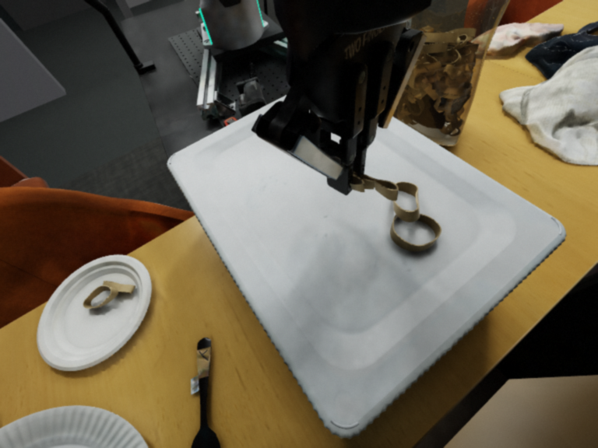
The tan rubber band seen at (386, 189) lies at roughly 20.4 cm from the camera.
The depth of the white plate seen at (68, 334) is 39.5 cm.
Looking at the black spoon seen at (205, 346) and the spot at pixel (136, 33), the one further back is the spot at pixel (136, 33).
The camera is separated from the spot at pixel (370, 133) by 18.5 cm.
